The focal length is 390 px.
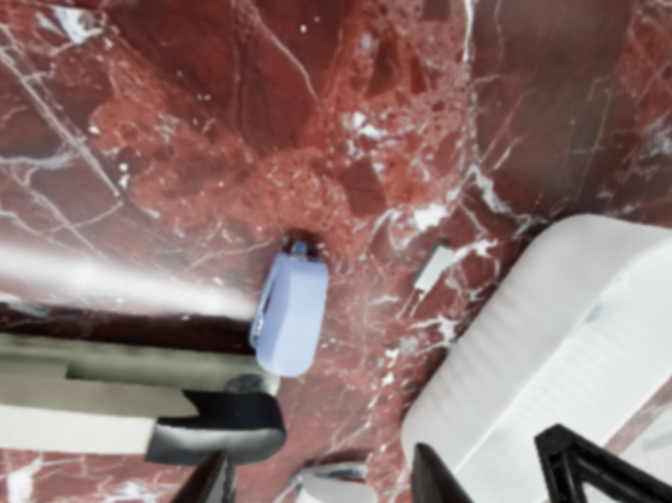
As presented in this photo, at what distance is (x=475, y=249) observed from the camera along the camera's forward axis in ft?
0.812

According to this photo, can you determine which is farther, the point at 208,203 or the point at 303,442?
the point at 303,442

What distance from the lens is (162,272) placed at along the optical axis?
0.589 ft

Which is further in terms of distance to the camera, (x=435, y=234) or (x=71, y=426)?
(x=435, y=234)

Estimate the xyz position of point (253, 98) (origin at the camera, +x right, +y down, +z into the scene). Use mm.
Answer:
(-33, -61, 163)

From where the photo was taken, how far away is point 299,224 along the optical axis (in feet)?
0.639

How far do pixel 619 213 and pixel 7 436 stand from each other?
14.75 inches

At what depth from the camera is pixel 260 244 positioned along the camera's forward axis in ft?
0.629

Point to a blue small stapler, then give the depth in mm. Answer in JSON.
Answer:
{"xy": [301, 308], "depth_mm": 179}

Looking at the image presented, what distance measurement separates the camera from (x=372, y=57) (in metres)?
0.173

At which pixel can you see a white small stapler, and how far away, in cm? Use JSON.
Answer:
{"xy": [317, 493], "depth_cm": 26.7}

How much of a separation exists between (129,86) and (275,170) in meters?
0.062

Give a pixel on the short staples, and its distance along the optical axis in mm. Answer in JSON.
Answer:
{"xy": [433, 266], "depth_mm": 232}

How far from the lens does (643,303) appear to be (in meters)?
0.311

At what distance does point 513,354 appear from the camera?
8.94 inches

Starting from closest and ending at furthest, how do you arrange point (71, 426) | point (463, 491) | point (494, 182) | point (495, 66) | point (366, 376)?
1. point (463, 491)
2. point (71, 426)
3. point (495, 66)
4. point (494, 182)
5. point (366, 376)

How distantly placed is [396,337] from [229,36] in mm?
191

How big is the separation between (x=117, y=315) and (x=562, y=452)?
0.215 m

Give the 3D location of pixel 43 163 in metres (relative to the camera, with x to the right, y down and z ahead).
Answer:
(-0.107, -0.031, 0.146)

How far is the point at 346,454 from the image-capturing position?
0.297m
